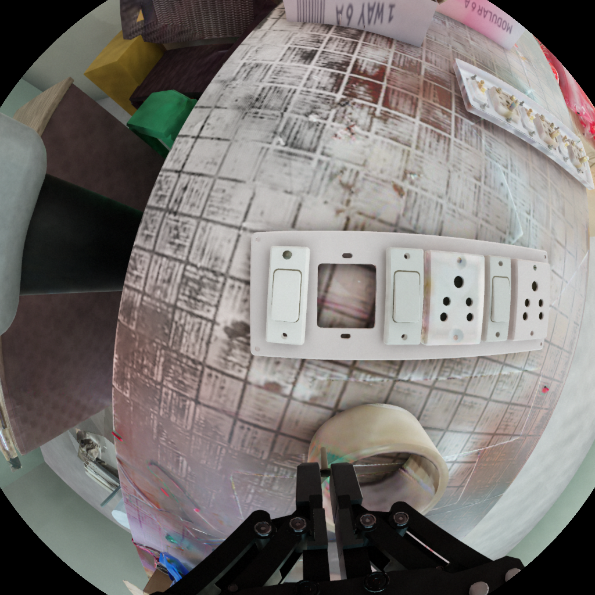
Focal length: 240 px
The straight-line distance between the white assembled switchboard at [477, 92] and the white switch module at [398, 297] is two hundred twenty-three millimetres.
The white switch module at [398, 297] is at a depth of one hundred twenty-nine millimetres.
The white socket module at [444, 295] is at a depth of one hundred twenty-six millimetres.
